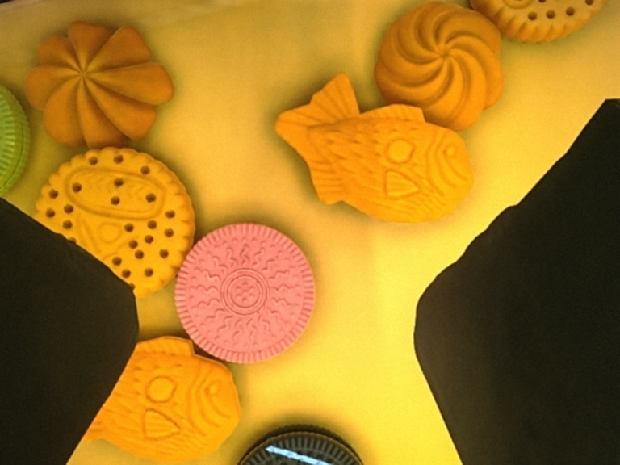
Measured from the camera, the orange fish-shaped cookie seen at column 386, row 175 sits behind point column 529, row 318 by 10.6 centimeters.
Point column 203, row 162 lies at a distance from the orange fish-shaped cookie seen at column 386, row 175 of about 6.1 centimeters.
In camera coordinates, the pink round cookie seen at column 251, row 301 has a depth of 16.6 centimeters.
The distance between the lens and point column 368, row 252 is 17.6 centimeters.
